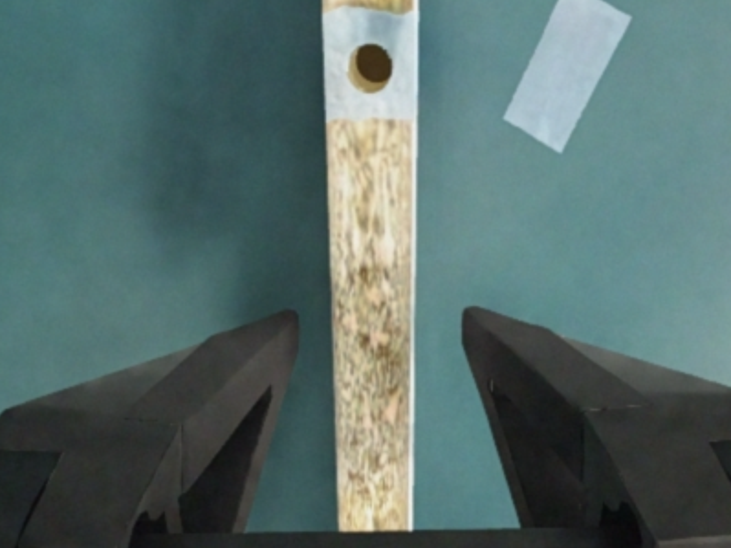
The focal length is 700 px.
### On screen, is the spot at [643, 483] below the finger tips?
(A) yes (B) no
(A)

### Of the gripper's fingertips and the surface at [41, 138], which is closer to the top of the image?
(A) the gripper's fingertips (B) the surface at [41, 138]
(B)

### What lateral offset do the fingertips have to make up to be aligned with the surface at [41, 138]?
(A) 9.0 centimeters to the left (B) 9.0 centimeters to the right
(A)

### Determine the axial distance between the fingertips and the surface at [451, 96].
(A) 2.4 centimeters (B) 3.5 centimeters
(B)

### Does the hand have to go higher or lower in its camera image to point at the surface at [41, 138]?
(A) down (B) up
(B)

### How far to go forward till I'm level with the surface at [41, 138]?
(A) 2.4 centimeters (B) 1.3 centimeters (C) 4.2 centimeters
(C)

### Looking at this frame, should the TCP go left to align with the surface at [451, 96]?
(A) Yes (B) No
(B)

